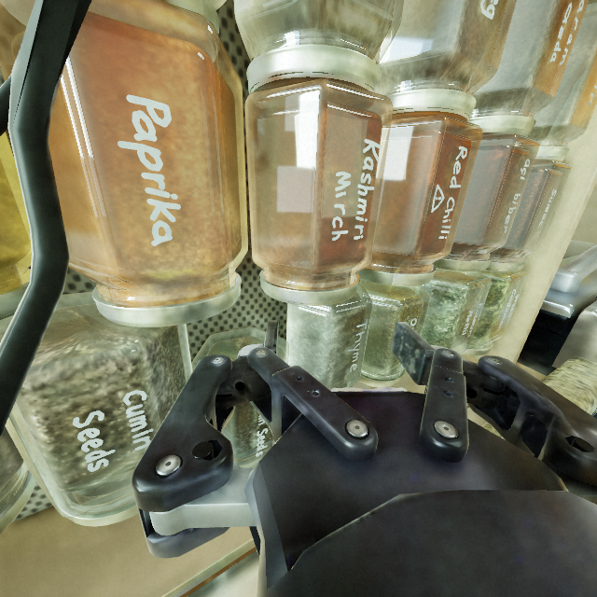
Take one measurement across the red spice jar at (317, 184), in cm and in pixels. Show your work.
Real size ≈ 6.6 cm
Opposite edges: (248, 184), (382, 184)
Size in pixels = 382 - 248 = 134 px
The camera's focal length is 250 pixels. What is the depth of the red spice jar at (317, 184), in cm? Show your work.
Depth = focal length * real size / size in pixels = 250 * 6.6 / 134 = 12.3 cm
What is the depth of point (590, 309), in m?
0.283
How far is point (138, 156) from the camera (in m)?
0.075
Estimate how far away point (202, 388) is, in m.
0.091
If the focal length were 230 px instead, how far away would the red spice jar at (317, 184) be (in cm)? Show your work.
Depth = focal length * real size / size in pixels = 230 * 6.6 / 134 = 11.3 cm
